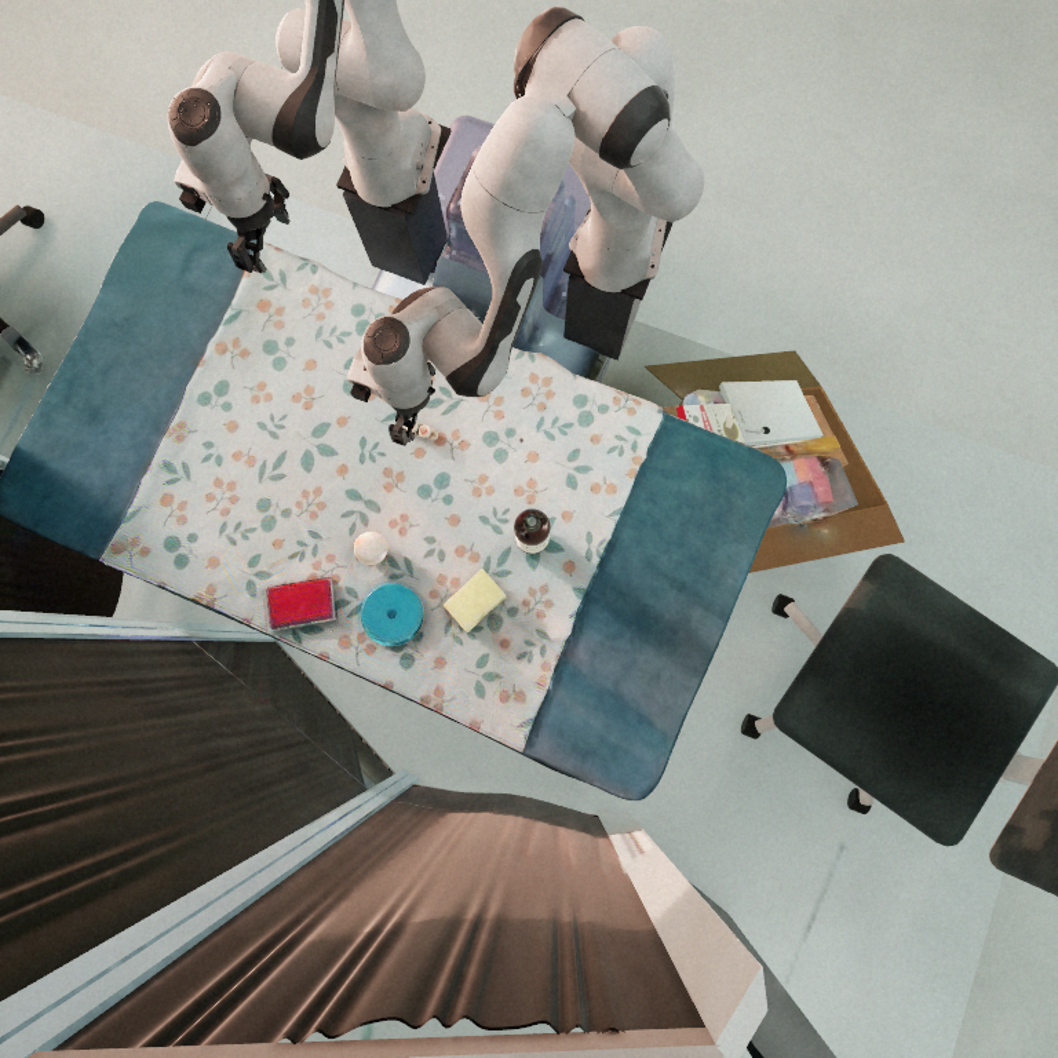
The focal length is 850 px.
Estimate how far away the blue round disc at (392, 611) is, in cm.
159.2
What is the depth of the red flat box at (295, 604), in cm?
158.6
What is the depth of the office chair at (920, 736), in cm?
182.8
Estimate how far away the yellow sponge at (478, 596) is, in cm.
157.4
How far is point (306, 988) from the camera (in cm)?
64.7
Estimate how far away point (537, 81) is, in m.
1.04
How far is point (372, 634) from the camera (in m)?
1.58
